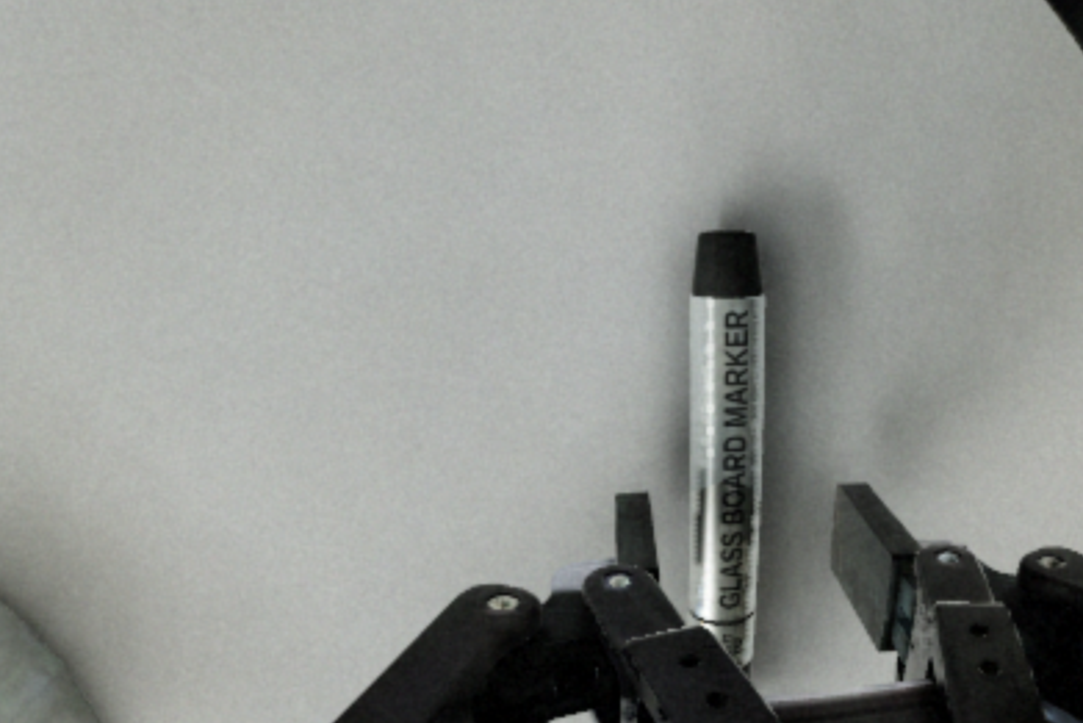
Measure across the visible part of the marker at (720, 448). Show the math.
Real span ≈ 1.5 cm
Opposite edges: (689, 448), (761, 448)
Apparent span = 761 - 689 = 72 px
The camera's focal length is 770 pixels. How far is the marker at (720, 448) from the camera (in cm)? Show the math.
Distance from the camera = focal length × real span / apparent span = 770 × 1.5 / 72 = 16.0 cm
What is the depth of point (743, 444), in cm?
15.4
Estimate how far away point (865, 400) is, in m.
0.170
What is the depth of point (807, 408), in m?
0.170
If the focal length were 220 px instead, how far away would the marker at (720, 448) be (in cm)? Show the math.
Distance from the camera = focal length × real span / apparent span = 220 × 1.5 / 72 = 4.6 cm
